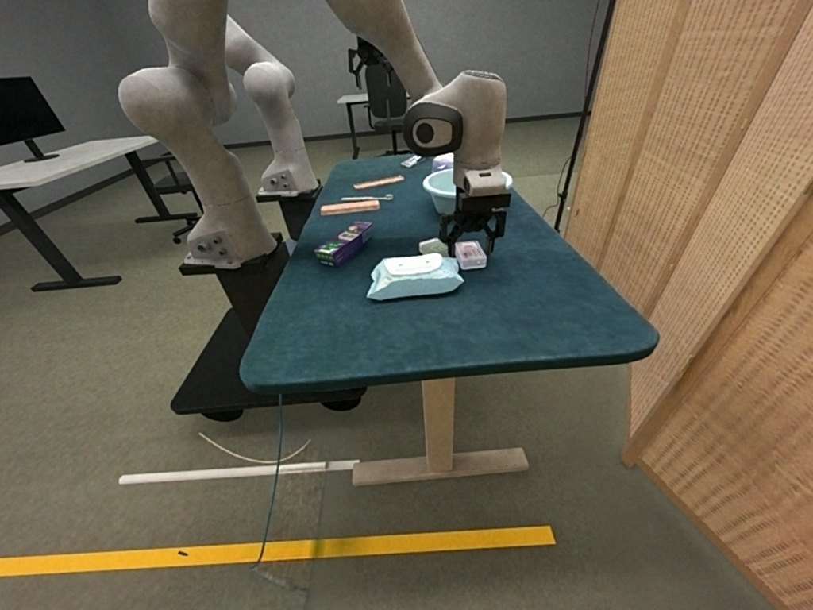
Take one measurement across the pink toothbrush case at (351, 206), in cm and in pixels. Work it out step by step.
Physical span ≈ 19.0 cm
Edges: (320, 210), (379, 204)
Apparent span = √((379 − 320)² + (210 − 204)²) = 59 px
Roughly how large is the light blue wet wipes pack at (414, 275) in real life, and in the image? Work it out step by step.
Physical span ≈ 17.5 cm
Edges: (374, 280), (458, 270)
Apparent span = √((458 − 374)² + (280 − 270)²) = 85 px
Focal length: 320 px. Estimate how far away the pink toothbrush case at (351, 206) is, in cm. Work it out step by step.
Depth = focal length × physical span ÷ apparent span = 320 × 19.0 ÷ 59 = 103.1 cm
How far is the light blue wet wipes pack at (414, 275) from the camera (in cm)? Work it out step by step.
Depth = focal length × physical span ÷ apparent span = 320 × 17.5 ÷ 85 = 65.9 cm
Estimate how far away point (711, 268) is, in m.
0.814
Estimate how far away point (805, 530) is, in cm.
65.2
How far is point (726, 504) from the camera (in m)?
0.791
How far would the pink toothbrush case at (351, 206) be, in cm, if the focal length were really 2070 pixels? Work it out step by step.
Depth = focal length × physical span ÷ apparent span = 2070 × 19.0 ÷ 59 = 666.6 cm
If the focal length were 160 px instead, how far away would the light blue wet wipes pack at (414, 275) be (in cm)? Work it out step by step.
Depth = focal length × physical span ÷ apparent span = 160 × 17.5 ÷ 85 = 32.9 cm
